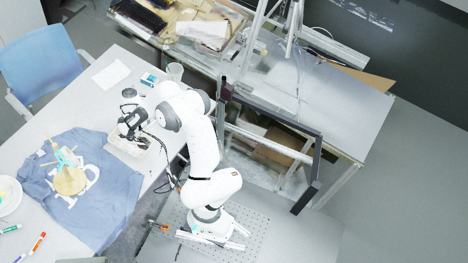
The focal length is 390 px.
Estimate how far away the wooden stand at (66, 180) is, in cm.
201.1
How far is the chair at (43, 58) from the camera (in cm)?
230.7
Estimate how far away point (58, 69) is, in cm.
240.4
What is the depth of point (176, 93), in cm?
144.1
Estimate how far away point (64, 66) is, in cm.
241.3
